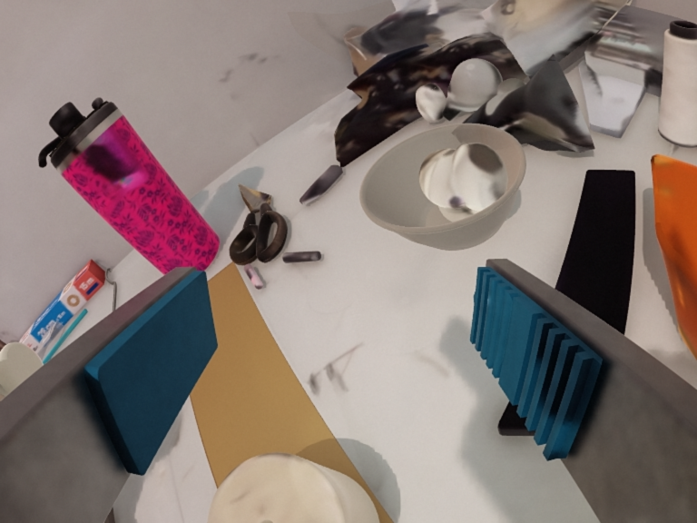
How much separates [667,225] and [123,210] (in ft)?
1.534

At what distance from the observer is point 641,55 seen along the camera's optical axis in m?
0.286

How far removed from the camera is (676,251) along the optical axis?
128 mm

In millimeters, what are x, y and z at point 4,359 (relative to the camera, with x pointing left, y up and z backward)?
(322, -91, -217)

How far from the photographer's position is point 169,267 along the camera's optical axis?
406 millimetres

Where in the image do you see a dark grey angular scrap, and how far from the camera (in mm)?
[554, 107], 252 mm

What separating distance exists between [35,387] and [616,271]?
258mm

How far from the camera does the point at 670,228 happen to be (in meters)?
0.137

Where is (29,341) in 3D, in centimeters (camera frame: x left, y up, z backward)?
(69.2, -17.4, -54.7)

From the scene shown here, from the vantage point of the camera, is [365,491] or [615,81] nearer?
[365,491]

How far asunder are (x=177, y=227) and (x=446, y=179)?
12.12 inches

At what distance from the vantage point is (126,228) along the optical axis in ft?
1.170

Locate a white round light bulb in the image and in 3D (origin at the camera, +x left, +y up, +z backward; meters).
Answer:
[475, 80], at (-0.146, 0.209, -0.361)

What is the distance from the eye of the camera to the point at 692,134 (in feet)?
0.686

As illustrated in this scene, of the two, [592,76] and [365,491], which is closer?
[365,491]

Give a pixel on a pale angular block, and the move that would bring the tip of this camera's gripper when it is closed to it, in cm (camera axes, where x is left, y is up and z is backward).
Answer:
(604, 100), offset (-29.0, 19.3, -21.7)

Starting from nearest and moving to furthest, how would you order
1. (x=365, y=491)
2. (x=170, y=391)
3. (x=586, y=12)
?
1. (x=170, y=391)
2. (x=365, y=491)
3. (x=586, y=12)

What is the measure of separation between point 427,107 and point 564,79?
16.8cm

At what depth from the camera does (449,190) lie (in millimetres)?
243

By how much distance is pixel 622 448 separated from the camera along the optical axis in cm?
3.3

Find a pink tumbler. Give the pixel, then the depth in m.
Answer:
(125, 175), 0.327 m
